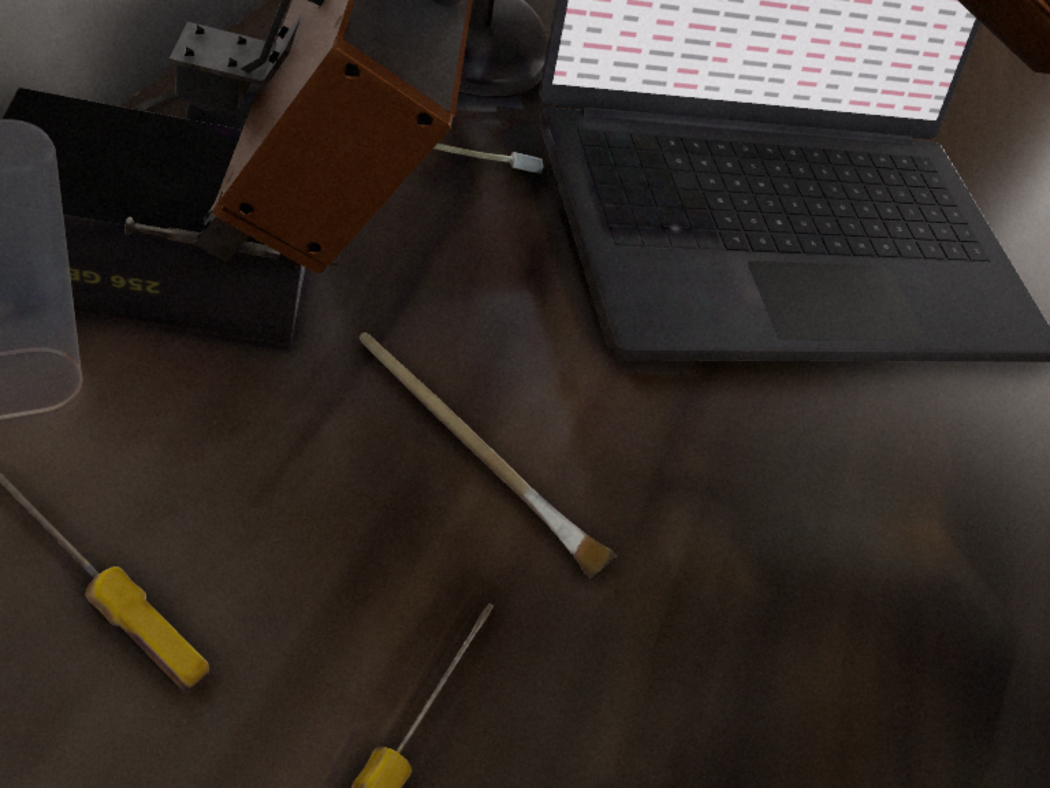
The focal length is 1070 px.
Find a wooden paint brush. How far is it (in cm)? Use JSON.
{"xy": [584, 553], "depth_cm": 50.0}
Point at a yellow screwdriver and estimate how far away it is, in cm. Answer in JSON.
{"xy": [387, 765], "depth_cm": 40.0}
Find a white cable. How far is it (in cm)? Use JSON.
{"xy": [533, 166], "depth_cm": 68.8}
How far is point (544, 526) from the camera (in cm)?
51.2
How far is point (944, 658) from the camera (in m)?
0.52
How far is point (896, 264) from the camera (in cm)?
69.9
